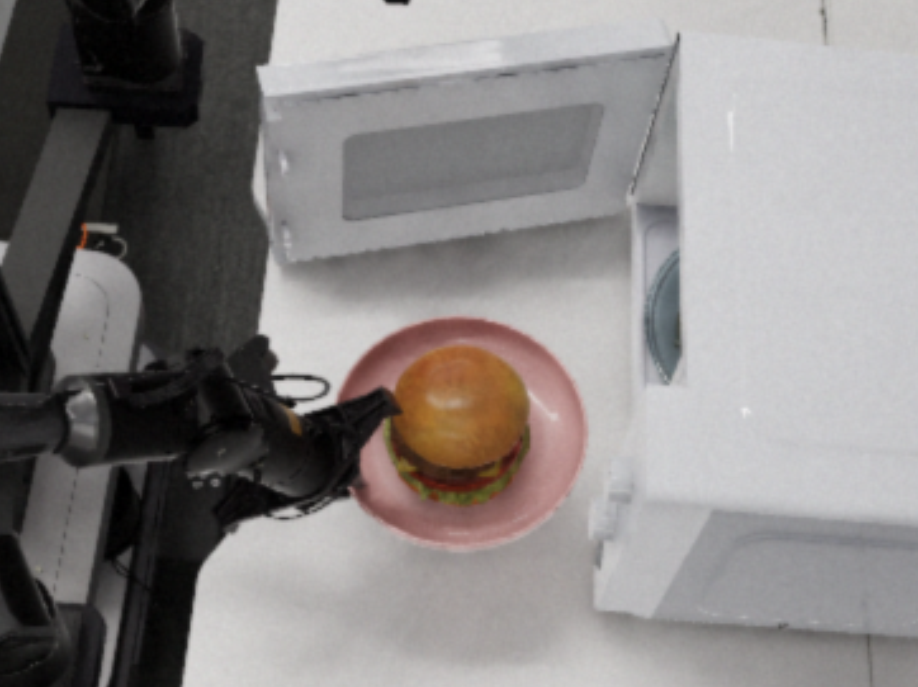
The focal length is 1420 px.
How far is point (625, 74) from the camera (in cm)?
122.0
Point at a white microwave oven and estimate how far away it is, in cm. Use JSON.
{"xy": [833, 477], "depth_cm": 103.8}
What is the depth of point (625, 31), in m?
1.198
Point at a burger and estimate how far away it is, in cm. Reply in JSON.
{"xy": [480, 434], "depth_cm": 107.4}
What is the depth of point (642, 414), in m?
1.063
